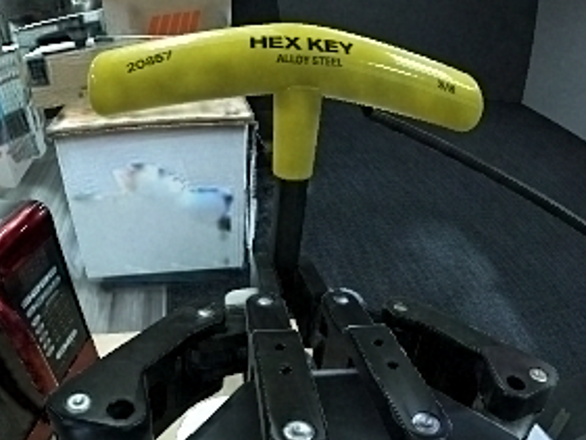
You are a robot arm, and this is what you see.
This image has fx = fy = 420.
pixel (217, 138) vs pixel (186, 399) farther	Pixel (217, 138).
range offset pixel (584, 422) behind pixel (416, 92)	20.3 inches.
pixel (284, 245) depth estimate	5.9 inches.
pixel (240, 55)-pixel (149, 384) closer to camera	Pixel (149, 384).
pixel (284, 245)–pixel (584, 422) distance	34.0 inches.
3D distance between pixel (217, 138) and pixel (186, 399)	59.0 inches.
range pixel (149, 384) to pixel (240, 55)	3.6 inches.
